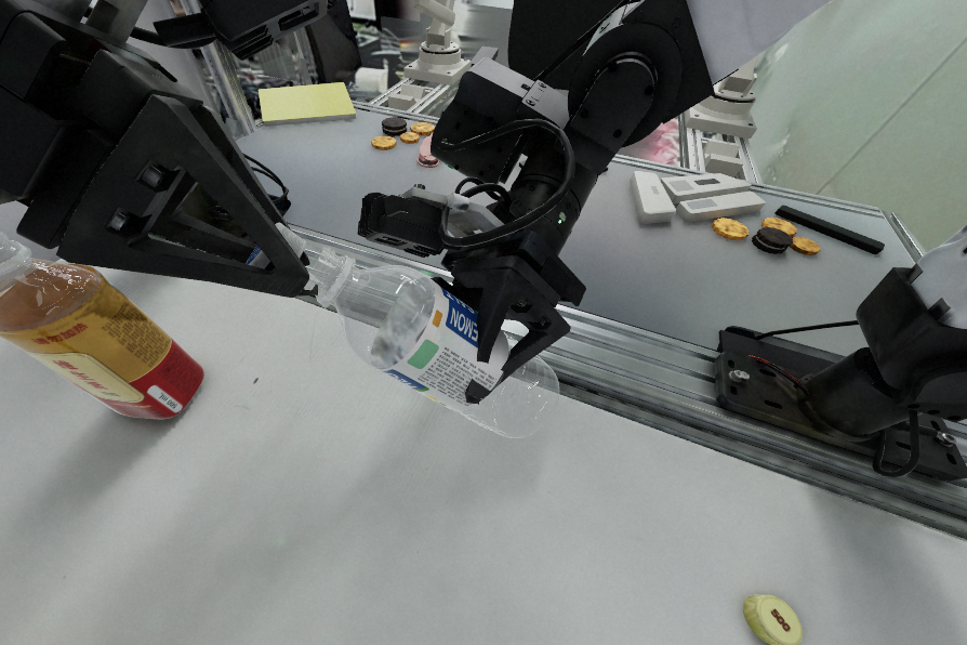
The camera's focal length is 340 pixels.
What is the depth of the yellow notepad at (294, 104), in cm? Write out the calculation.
Real size ≈ 19.2 cm
Opposite edges: (260, 107), (350, 100)
Size in pixels = sqrt((350 - 260)^2 + (107 - 100)^2) = 90 px
Depth = focal length * real size / size in pixels = 340 * 19.2 / 90 = 72.5 cm
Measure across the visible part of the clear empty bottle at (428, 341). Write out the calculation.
Real size ≈ 6.3 cm
Opposite edges: (400, 381), (459, 299)
Size in pixels = sqrt((459 - 400)^2 + (381 - 299)^2) = 101 px
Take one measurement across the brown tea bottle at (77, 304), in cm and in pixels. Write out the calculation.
Real size ≈ 7.7 cm
Opposite edges: (40, 362), (99, 271)
Size in pixels = sqrt((99 - 40)^2 + (362 - 271)^2) = 108 px
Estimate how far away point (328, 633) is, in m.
0.24
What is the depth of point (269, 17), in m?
0.12
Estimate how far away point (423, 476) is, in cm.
30.8
